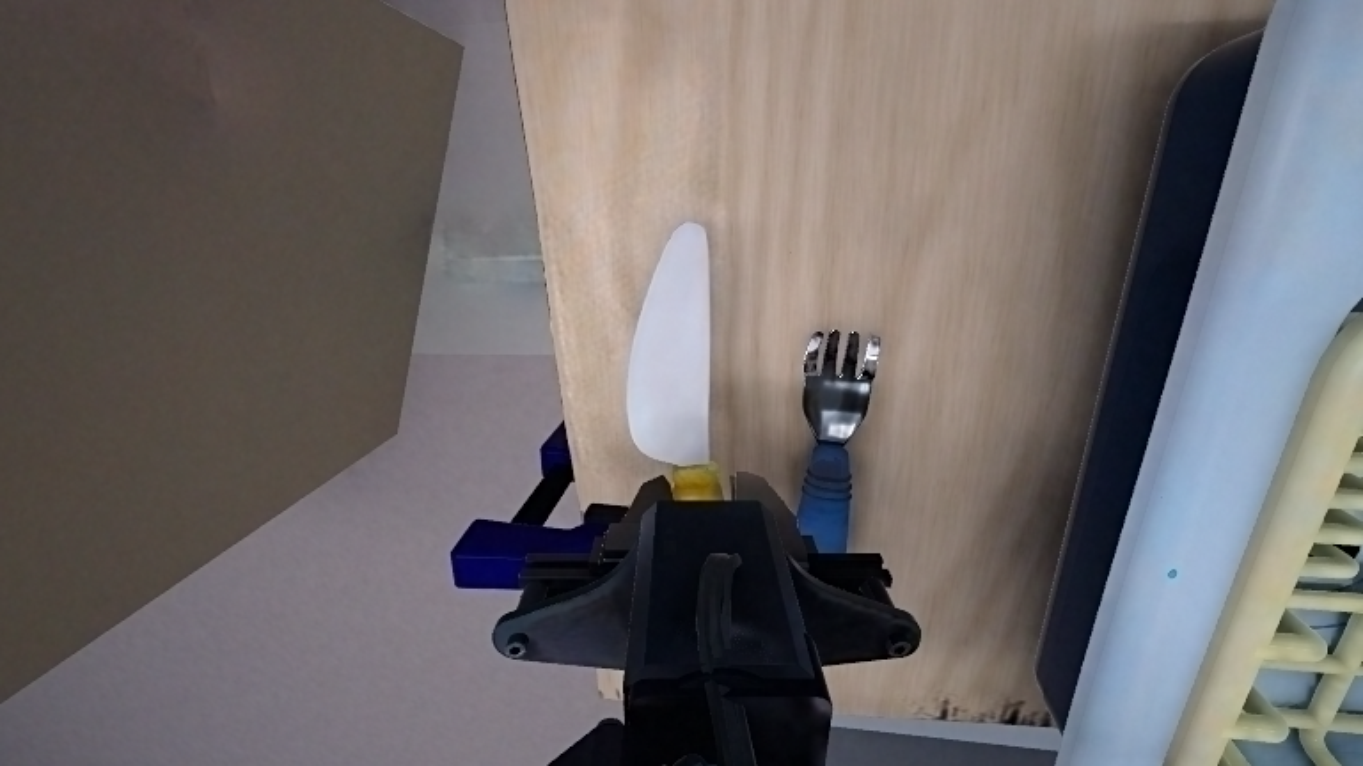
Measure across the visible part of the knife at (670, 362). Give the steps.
Physical span ≈ 2.5 cm
Endpoints: (628, 365), (709, 360)
Span in pixels = √((709 - 628)² + (365 - 360)²) = 81 px
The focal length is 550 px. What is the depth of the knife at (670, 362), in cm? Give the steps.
Depth = focal length × physical span / span in pixels = 550 × 2.5 / 81 = 17.0 cm
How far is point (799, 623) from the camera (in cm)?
9.1
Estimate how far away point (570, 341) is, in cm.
22.0
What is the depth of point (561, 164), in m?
0.197
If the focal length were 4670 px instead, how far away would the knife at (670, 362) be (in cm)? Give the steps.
Depth = focal length × physical span / span in pixels = 4670 × 2.5 / 81 = 144.1 cm
